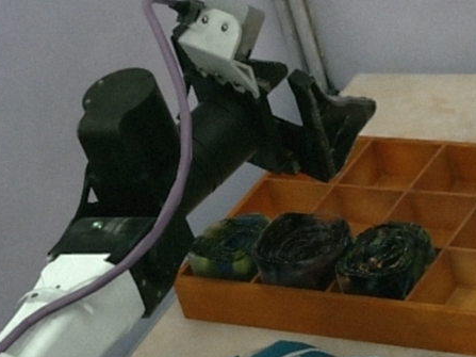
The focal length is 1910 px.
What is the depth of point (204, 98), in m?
1.477
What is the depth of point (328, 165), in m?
1.466
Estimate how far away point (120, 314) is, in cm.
132.9
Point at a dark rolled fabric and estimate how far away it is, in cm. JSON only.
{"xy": [376, 261], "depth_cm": 173.5}
